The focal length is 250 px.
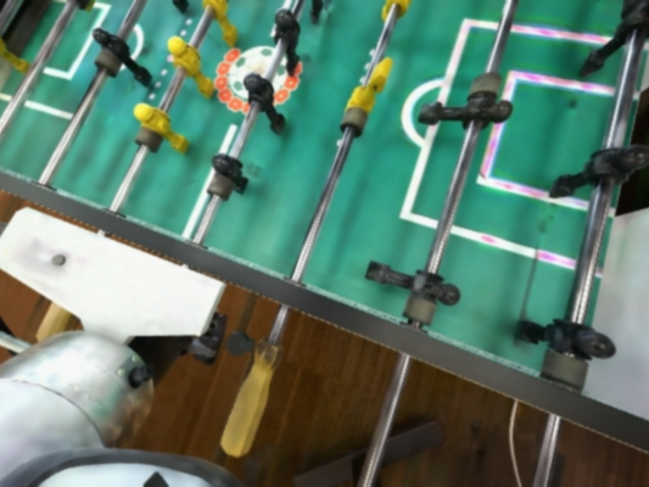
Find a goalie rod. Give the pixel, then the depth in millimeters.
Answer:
(583,337), 265 millimeters

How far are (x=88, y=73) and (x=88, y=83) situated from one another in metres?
0.026

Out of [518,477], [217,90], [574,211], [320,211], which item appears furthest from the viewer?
[518,477]

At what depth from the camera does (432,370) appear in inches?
41.08

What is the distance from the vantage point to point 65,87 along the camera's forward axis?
494 millimetres

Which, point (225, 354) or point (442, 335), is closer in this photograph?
point (442, 335)

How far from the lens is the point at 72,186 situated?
1.463 feet

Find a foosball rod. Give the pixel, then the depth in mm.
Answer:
(262, 93), 351 mm

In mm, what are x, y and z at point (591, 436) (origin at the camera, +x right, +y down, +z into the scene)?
(936, 688, 985)

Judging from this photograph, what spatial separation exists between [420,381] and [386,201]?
92.8 cm

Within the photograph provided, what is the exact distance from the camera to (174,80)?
1.236ft

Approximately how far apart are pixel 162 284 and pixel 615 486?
157.4 centimetres

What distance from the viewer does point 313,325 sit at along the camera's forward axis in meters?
1.095

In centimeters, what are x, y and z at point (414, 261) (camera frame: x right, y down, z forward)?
(13.1, 2.7, 38.8)

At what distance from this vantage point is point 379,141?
16.82 inches

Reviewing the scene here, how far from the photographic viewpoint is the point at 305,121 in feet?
1.453

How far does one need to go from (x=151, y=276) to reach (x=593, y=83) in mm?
646

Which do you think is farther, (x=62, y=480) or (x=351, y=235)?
(x=351, y=235)

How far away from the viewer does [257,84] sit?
1.118 ft
